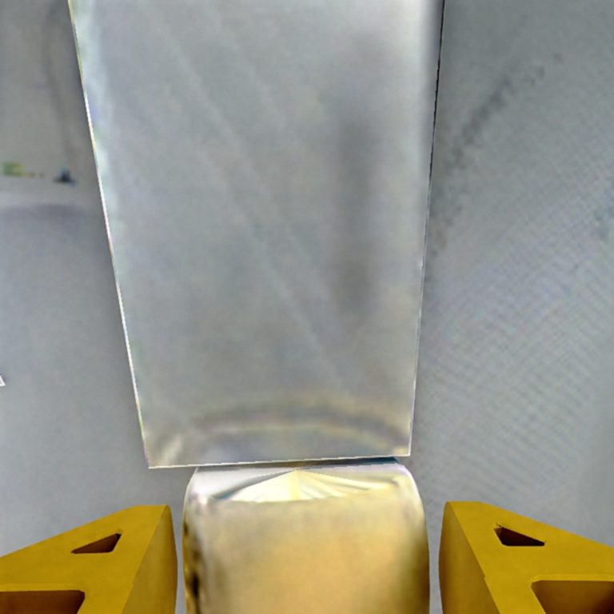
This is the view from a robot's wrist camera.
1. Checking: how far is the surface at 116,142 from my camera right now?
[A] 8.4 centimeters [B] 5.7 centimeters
[A]
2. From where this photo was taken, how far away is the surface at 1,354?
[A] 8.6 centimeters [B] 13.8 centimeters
[B]
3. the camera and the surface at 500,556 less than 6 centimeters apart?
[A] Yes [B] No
[B]
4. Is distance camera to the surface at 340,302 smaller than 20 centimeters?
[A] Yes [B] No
[A]
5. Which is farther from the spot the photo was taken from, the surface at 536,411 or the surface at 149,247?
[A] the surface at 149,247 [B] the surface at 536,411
[B]
